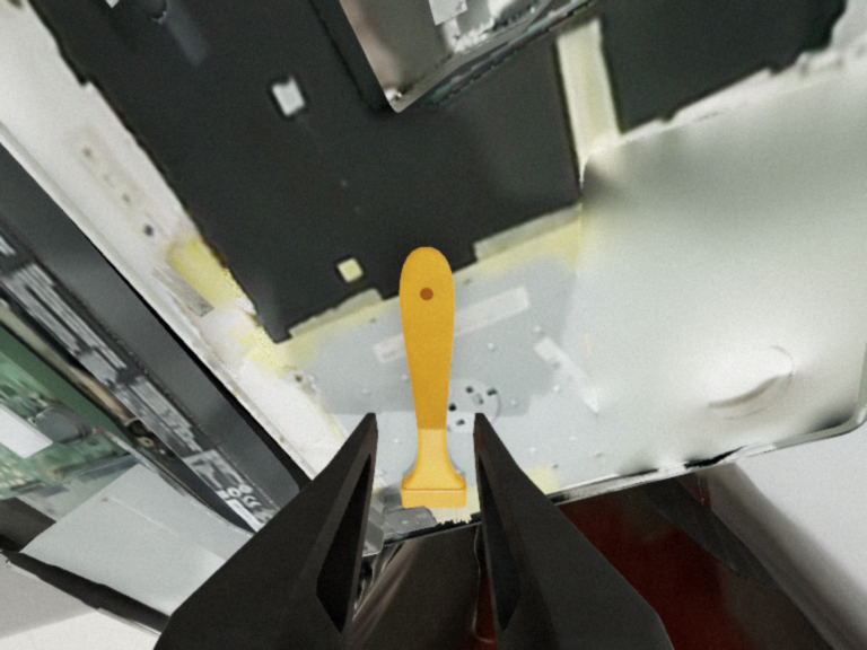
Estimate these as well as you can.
How far left or right should I steer the arm to line up with the small metal bracket? Report lengths in cm. Roughly is fine.
Left 9 cm
Determine which is closer to the fingertips between the point at [612, 234] and the point at [663, 150].
The point at [612, 234]
Please report the left/right offset of the point at [737, 158] from the gripper. Report lengths in cm. Roughly is fine.
Right 9 cm
In the approach direction, what's the distance between the fingertips and the point at [737, 158]? Report lengths in cm. Roughly is fine.
Roughly 2 cm
